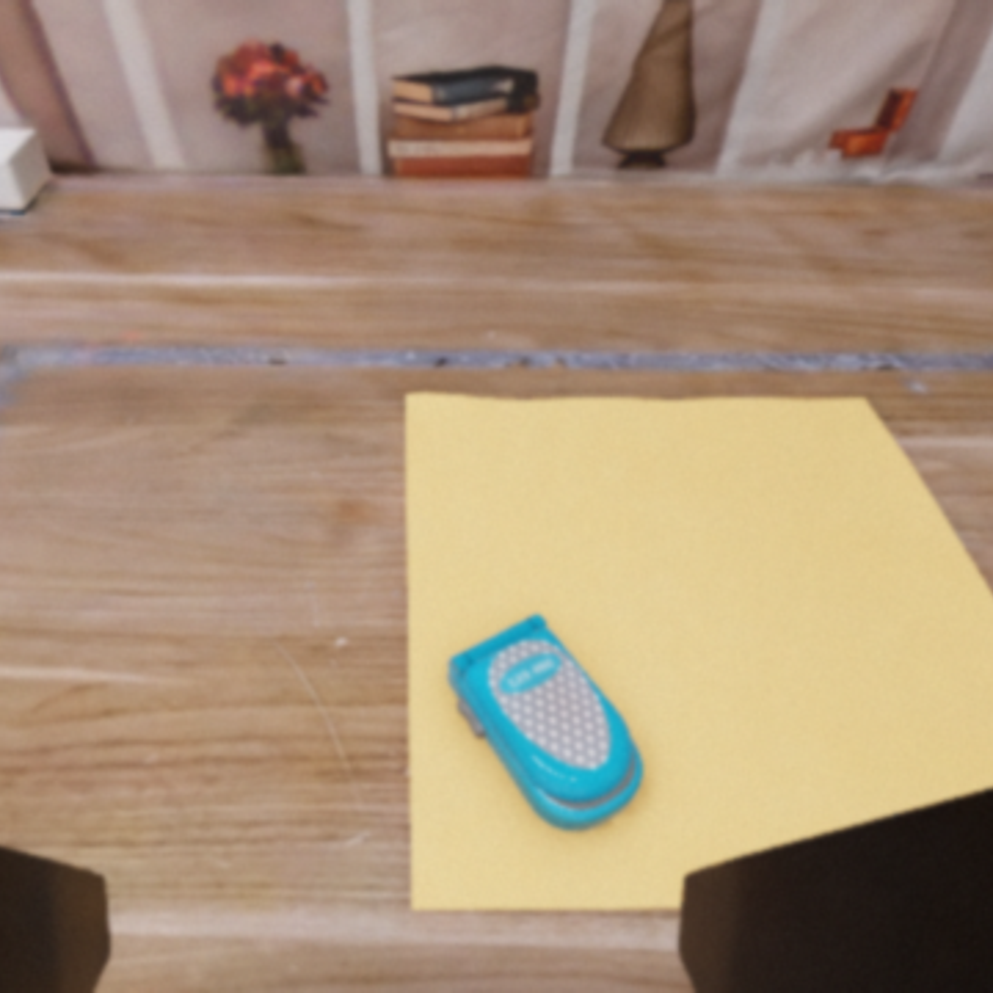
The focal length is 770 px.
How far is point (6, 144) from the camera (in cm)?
65.5
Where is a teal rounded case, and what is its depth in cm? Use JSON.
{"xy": [577, 737], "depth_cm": 31.7}
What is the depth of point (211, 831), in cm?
32.2
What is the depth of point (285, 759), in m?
0.342
